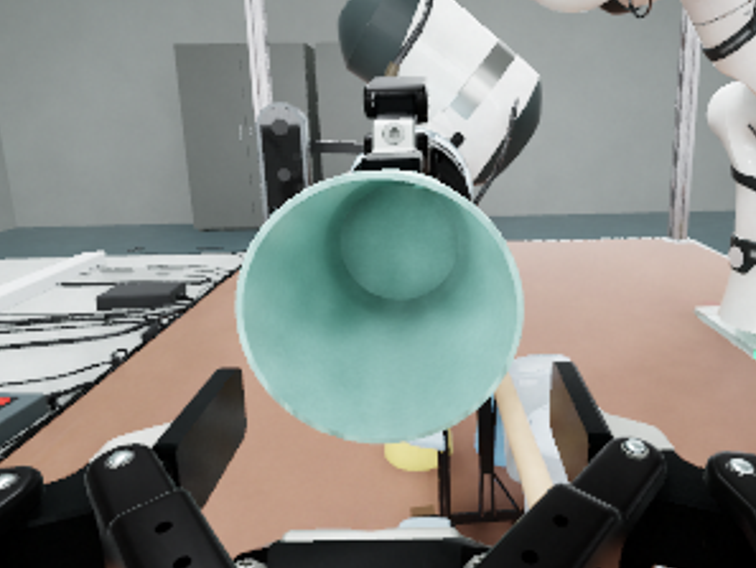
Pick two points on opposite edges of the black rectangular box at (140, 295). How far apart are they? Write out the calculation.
Real size ~ 15.1 cm
Edges: (94, 298), (175, 294)
Apparent size = sqrt((175 - 94)**2 + (298 - 294)**2) = 81 px
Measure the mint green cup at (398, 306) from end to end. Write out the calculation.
Real size ~ 7.4 cm
Edges: (236, 306), (524, 306)
Apparent size = 524 - 236 = 288 px
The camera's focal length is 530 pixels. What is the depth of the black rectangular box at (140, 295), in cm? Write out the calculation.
Depth = focal length * real size / apparent size = 530 * 15.1 / 81 = 98.8 cm
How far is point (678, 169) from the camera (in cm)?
143.4
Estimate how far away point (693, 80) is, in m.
1.390
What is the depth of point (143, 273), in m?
1.277
